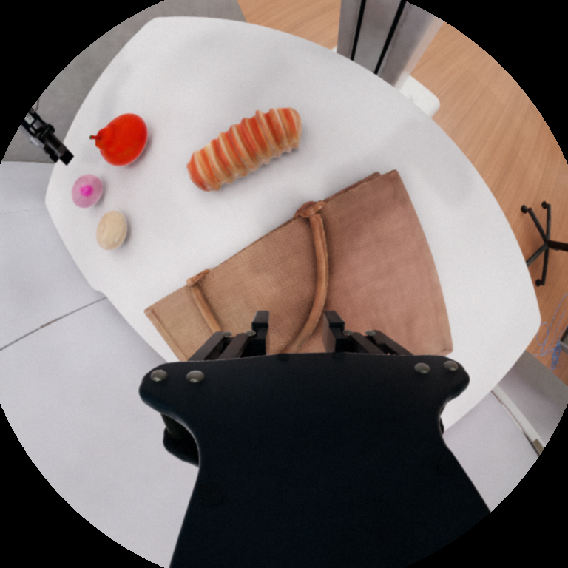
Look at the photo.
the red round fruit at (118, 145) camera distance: 185 mm
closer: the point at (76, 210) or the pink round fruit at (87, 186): The pink round fruit at (87, 186)
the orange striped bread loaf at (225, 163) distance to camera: 195 mm
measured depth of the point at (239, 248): 261 mm
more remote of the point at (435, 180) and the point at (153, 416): The point at (153, 416)
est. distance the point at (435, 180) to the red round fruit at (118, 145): 431 mm
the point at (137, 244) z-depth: 281 mm
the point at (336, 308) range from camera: 245 mm
